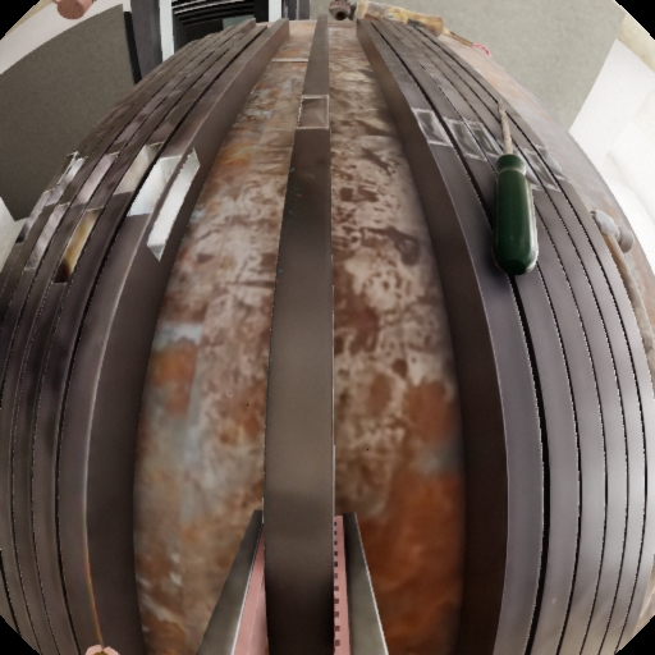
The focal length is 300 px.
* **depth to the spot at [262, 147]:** 8.0 in
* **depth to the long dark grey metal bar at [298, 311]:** 3.5 in
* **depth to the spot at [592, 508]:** 3.0 in
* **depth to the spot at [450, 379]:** 5.4 in
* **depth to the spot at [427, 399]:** 5.3 in
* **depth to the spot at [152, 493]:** 4.4 in
